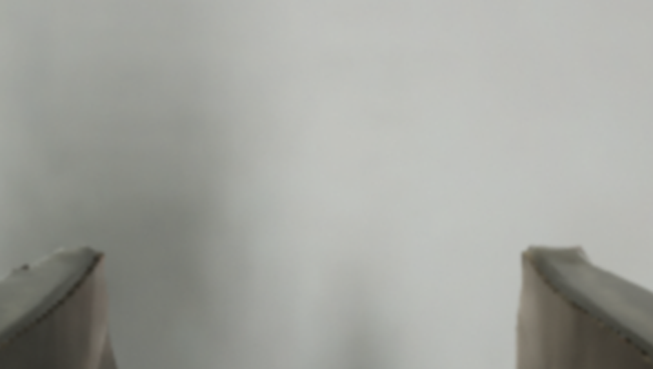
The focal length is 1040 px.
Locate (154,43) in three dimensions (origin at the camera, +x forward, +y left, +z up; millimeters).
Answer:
(179, 30, 24)

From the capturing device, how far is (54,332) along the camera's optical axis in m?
0.07

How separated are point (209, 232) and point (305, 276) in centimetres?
1.8

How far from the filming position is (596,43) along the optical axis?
179mm

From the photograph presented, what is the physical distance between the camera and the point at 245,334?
0.558 feet

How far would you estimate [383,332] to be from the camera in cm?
17.0

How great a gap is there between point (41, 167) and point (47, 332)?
0.11 meters

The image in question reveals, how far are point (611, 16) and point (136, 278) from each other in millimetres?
92

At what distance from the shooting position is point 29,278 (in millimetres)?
78

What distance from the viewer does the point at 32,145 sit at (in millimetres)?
176

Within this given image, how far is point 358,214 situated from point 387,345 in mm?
22

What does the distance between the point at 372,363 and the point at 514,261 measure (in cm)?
2.9

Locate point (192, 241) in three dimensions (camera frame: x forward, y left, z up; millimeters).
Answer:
(173, 22, -9)

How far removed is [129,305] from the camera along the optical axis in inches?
6.73

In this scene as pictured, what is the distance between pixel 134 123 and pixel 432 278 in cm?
5.7

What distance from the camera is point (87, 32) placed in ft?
0.59

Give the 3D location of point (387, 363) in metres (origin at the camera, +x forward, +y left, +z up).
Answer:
(0.169, -0.010, -0.029)

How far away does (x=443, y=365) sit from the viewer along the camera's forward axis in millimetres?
169
